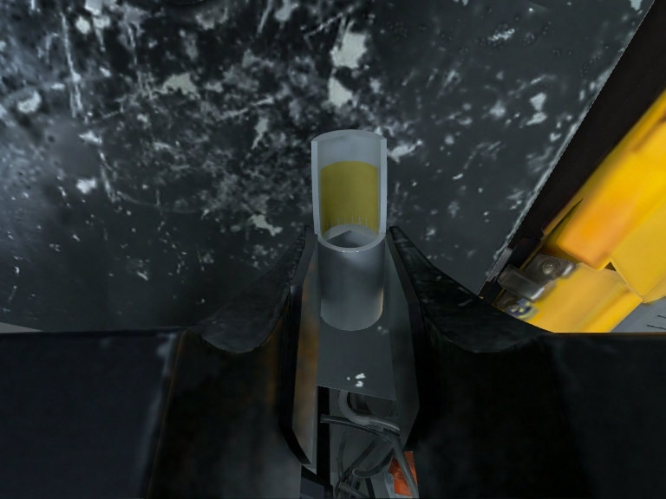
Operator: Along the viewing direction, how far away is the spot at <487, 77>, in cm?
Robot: 19.2 cm.
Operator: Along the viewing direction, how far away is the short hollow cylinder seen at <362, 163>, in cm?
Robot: 13.4 cm.
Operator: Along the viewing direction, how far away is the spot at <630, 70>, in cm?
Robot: 27.2 cm.
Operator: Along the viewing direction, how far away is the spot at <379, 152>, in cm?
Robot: 12.8 cm.
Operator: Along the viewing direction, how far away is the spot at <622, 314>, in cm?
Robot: 26.1 cm.
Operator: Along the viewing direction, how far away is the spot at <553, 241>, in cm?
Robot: 26.1 cm.
